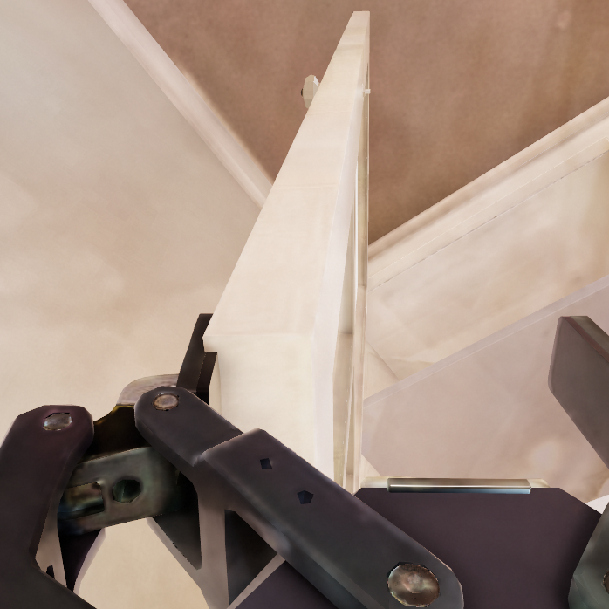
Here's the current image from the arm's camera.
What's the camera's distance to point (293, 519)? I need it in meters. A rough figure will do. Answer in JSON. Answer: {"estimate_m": 0.08}
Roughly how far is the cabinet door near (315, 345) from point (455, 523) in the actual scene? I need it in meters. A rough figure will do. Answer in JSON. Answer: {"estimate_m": 0.06}
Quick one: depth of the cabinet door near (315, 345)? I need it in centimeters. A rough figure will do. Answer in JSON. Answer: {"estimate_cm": 14}
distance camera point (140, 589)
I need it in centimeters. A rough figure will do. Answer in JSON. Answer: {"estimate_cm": 49}
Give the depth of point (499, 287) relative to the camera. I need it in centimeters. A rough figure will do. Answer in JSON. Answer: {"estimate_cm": 109}
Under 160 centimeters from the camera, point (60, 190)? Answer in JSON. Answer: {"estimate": true}
